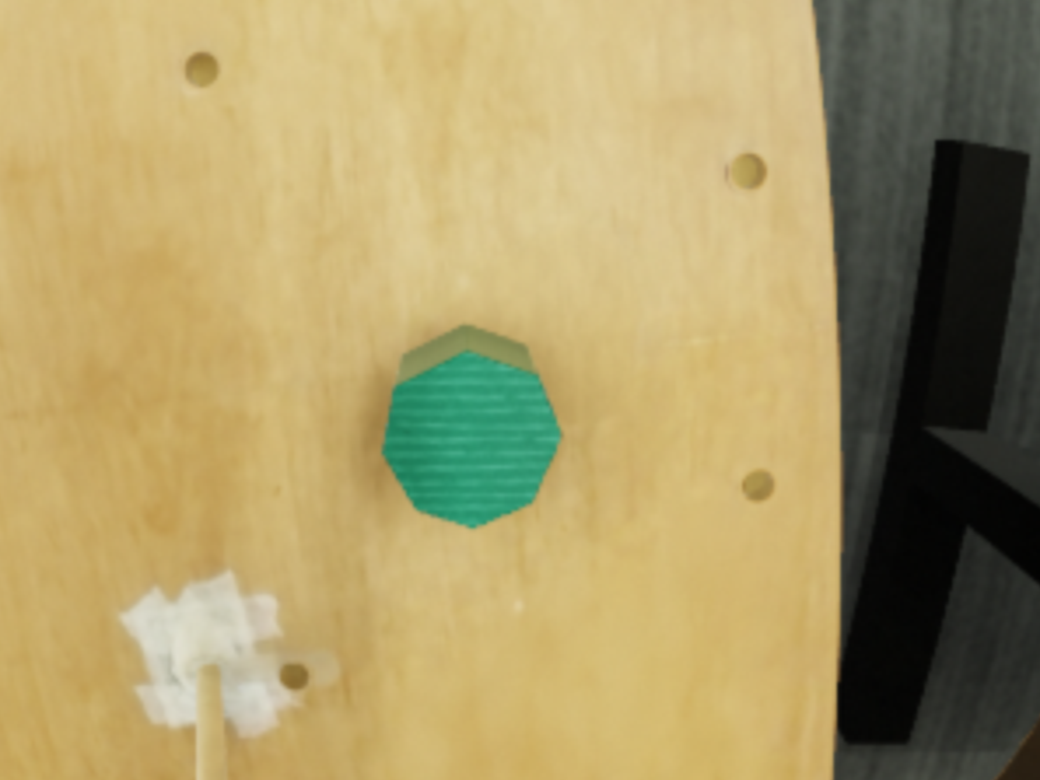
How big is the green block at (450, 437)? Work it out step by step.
Actual span ≈ 3.8 cm
Opposite edges: (389, 468), (545, 390)
Span in pixels = √((545 − 389)² + (468 − 390)²) = 174 px
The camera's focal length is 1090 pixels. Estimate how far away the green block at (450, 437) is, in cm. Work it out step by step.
Depth = focal length × actual span ÷ span in pixels = 1090 × 3.8 ÷ 174 = 23.8 cm
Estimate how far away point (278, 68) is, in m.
0.249
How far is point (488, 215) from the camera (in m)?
0.256
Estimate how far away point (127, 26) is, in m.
0.248
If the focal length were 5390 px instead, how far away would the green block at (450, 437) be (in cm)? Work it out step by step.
Depth = focal length × actual span ÷ span in pixels = 5390 × 3.8 ÷ 174 = 117.7 cm
